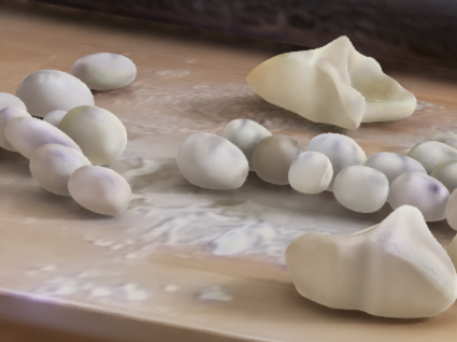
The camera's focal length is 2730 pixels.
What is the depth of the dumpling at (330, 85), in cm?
80.9
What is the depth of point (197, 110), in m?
0.813
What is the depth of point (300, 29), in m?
0.883
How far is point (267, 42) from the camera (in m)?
0.906
